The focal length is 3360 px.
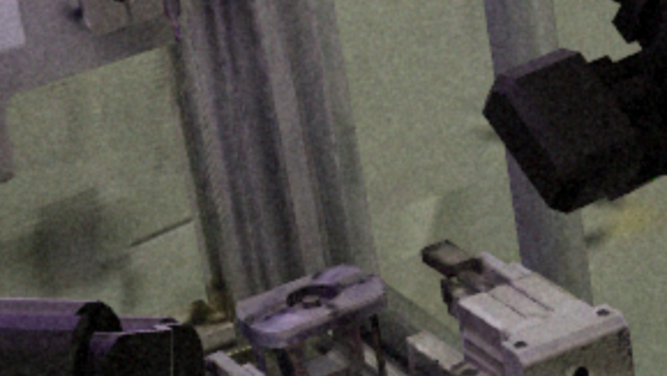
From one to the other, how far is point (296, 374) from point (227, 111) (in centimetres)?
65.0

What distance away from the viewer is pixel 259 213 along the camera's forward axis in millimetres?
2445

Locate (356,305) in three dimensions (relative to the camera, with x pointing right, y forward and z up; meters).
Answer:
(0.012, 1.765, -0.062)

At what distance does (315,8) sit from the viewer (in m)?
2.363

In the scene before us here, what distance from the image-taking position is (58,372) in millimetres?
1132

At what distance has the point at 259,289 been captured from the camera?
246.3 cm

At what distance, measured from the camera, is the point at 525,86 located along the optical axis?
136.7 centimetres

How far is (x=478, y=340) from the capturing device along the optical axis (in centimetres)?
172.8

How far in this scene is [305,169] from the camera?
245.0 cm

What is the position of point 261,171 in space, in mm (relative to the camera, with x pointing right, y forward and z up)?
(-52, 2434, 12)

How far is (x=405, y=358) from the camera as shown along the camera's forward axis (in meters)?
2.377

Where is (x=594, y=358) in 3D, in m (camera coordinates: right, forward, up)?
(0.131, 1.689, -0.086)

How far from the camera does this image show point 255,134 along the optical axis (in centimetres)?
242.3

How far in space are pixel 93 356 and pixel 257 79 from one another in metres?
1.275

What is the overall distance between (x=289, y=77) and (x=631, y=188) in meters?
1.002
